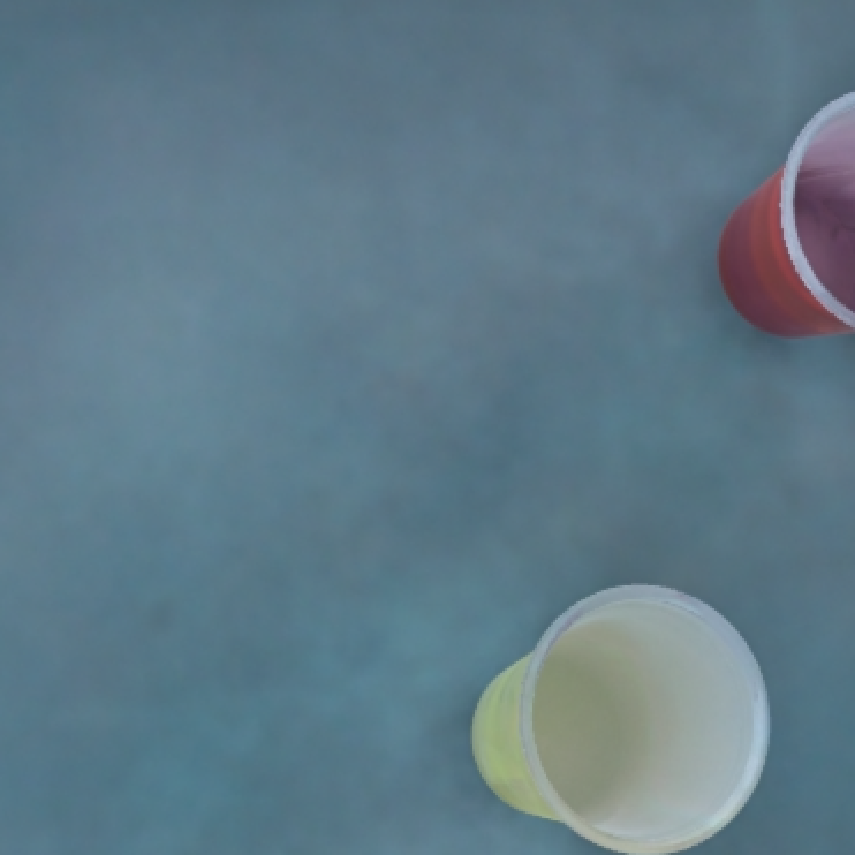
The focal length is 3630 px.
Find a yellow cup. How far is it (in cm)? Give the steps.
Position in the image: (676, 745)
Edge pixels: (542, 817), (735, 631)
Apparent size = √((735 - 542)² + (817 - 631)²) = 268 px
Real size ≈ 7.8 cm
Depth = focal length × real size / apparent size = 3630 × 7.8 / 268 = 105.6 cm
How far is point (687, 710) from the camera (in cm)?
104.6
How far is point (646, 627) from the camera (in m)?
1.032
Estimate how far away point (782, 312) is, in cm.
108.2
